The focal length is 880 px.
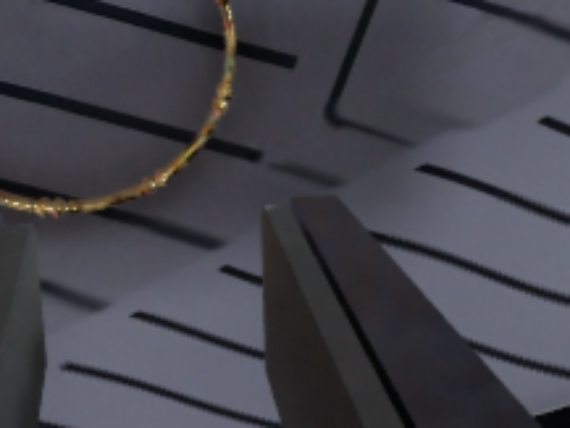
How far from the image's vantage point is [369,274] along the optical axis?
0.065m

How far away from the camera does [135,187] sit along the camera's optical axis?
0.529 ft

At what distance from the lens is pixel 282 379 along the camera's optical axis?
0.237 feet

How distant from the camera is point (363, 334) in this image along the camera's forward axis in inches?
2.24

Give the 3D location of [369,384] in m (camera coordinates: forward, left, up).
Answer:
(0.051, -0.004, -0.009)

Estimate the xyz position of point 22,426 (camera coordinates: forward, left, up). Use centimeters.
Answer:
(6.1, 1.9, -1.5)

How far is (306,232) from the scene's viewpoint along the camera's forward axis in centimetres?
7.3

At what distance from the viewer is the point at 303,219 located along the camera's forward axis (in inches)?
2.92

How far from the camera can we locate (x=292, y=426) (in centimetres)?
6.9

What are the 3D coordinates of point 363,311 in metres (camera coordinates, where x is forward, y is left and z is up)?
(0.059, -0.005, -0.006)

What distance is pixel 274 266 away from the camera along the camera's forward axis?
2.85 inches

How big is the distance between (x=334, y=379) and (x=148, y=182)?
0.112m

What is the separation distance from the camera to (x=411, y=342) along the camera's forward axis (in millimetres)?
56
